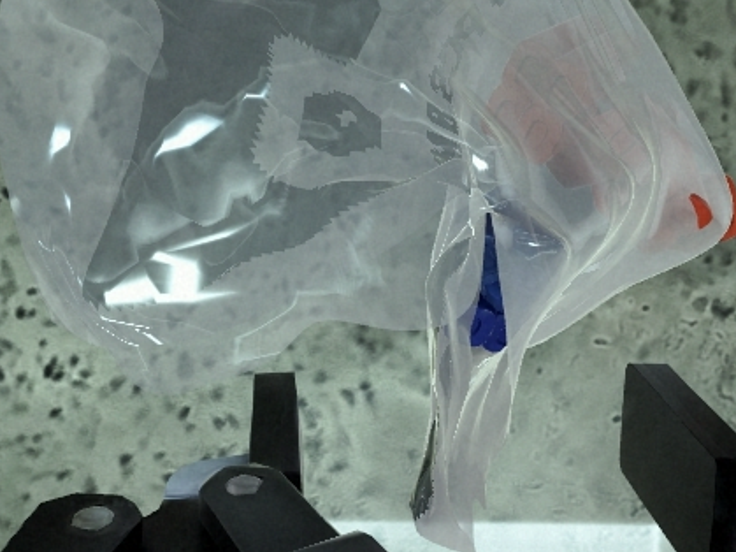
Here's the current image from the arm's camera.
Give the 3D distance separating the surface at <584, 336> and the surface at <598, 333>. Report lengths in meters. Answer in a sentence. The surface at <598, 333> lies at a distance from the surface at <584, 336> of about 0.004 meters.
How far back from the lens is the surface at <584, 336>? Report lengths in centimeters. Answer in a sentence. Along the camera's viewing axis, the surface at <584, 336> is 22.3 centimeters out.
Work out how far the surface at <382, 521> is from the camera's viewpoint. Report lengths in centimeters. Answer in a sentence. From the lens, the surface at <382, 521> is about 22.4 centimeters away.
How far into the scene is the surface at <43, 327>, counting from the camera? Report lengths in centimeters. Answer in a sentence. The surface at <43, 327> has a depth from the camera of 21.1 centimeters.
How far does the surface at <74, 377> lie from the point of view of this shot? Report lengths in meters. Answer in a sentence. Looking through the camera, the surface at <74, 377> is about 0.213 meters away.
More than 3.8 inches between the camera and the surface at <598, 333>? yes
